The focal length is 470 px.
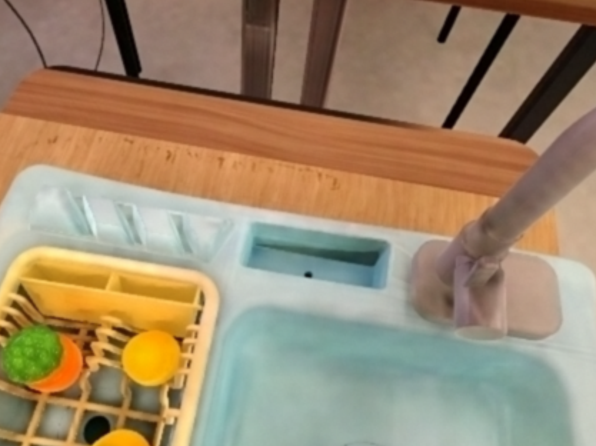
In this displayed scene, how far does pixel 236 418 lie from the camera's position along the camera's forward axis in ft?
0.993

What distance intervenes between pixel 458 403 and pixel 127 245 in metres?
0.245

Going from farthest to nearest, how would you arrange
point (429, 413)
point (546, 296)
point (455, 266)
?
1. point (429, 413)
2. point (546, 296)
3. point (455, 266)

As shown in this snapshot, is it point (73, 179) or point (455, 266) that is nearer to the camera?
point (455, 266)

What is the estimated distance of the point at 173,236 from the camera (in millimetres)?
284

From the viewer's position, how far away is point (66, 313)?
11.75 inches

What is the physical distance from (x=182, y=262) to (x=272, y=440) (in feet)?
0.427

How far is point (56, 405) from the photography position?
29.6cm

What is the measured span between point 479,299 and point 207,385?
0.154 meters

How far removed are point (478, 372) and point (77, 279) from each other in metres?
0.275

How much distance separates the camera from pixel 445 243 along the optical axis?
0.312 meters

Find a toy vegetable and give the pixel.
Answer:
(43,352)

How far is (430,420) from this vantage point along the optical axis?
32.0 centimetres

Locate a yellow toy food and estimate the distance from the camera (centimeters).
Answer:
(153, 350), 25.5 centimeters

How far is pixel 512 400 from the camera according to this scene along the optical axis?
0.322 m

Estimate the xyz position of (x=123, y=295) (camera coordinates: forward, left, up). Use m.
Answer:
(0.275, 0.105, -0.043)

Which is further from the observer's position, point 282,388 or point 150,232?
point 282,388

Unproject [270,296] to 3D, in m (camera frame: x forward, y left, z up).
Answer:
(0.292, 0.017, -0.046)

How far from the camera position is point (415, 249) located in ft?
1.046

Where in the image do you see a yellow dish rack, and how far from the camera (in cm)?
(107, 292), 27.5 cm
